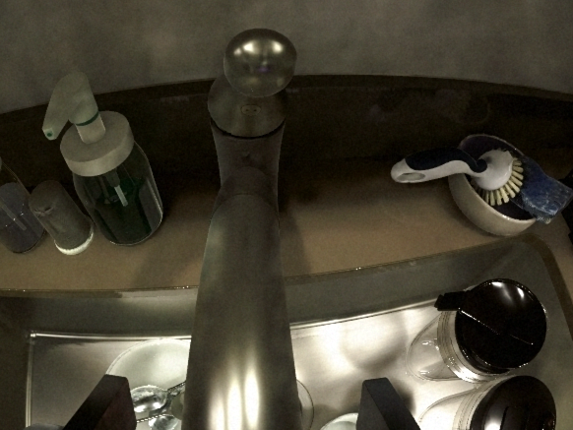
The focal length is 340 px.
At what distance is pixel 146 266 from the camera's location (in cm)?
29.2

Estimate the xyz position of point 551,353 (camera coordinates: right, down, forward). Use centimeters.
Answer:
(34.8, 18.6, 32.0)

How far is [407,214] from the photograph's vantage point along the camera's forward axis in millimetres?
346

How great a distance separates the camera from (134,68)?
0.256 meters

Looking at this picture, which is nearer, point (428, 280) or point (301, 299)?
point (301, 299)

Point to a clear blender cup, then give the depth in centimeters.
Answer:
(435, 356), 31.9 centimeters

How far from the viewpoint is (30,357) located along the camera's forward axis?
37.0cm

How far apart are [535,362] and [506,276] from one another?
0.135 m

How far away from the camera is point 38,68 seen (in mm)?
226

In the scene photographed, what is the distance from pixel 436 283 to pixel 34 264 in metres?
0.506

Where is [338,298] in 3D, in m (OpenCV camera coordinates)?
(0.065, 0.105, 0.410)

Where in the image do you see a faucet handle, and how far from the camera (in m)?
[269, 53], 0.098 m

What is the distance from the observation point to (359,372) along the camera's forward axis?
0.432 metres

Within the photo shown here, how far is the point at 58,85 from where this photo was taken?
0.575 ft

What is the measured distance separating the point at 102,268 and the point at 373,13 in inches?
13.42

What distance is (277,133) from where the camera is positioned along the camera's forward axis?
20.2cm

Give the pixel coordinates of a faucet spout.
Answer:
[233,402]

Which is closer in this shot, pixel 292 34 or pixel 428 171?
pixel 292 34

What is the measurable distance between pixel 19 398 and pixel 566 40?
0.877 m

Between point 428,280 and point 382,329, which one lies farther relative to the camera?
point 382,329
